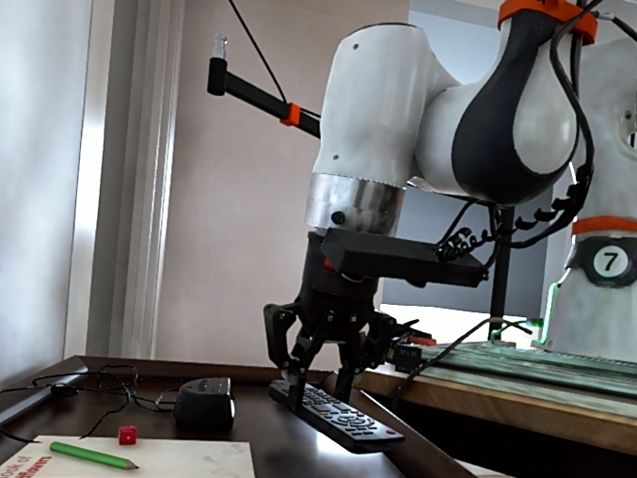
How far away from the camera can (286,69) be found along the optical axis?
1.961 meters

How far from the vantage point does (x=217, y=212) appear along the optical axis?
1.849 metres

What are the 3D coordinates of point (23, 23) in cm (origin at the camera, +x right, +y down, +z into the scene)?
(-34.4, -24.4, 60.7)

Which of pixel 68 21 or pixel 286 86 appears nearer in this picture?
pixel 68 21

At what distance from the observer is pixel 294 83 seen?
77.19 inches

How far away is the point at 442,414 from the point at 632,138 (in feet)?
1.577

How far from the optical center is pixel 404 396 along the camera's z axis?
602mm

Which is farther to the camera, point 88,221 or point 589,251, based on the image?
point 88,221

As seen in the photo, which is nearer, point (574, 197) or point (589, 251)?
point (574, 197)

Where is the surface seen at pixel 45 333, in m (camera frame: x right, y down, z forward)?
(-0.405, 0.145, 0.700)

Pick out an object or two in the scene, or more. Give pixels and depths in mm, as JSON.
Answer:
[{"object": "black remote control", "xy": [353, 438], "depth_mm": 357}, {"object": "black cable", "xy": [62, 391], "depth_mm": 553}, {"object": "black alarm clock", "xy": [216, 397], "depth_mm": 492}]

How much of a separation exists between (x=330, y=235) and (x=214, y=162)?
1.576 meters

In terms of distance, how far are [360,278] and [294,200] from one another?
154.7 cm

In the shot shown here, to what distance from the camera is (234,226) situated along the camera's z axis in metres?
1.854

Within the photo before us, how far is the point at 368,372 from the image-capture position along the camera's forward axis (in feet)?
2.105

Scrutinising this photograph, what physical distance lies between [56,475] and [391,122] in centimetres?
37.3

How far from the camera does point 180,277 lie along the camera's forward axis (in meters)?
1.793

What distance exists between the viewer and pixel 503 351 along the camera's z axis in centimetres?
77.8
